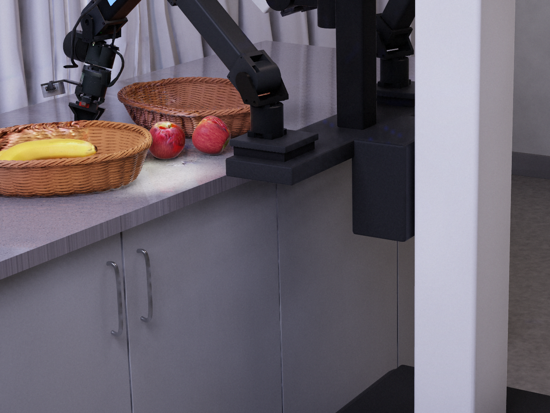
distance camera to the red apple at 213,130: 2.84 m
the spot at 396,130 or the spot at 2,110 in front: the spot at 396,130
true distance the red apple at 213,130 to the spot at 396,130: 0.36 m
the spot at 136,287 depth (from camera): 2.61 m
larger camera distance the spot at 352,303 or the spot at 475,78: the spot at 352,303
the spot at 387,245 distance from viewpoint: 3.32 m
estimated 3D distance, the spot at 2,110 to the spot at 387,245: 0.94 m
